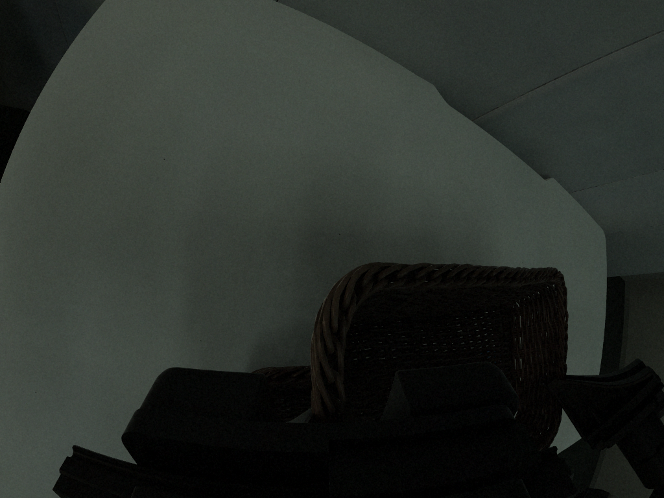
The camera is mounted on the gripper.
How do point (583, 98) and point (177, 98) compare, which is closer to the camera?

point (177, 98)

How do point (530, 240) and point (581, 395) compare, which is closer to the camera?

point (581, 395)

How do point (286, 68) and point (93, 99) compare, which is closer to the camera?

point (93, 99)

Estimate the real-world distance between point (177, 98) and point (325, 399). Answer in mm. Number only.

312

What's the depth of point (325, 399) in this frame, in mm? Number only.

125

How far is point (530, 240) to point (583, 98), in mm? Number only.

290

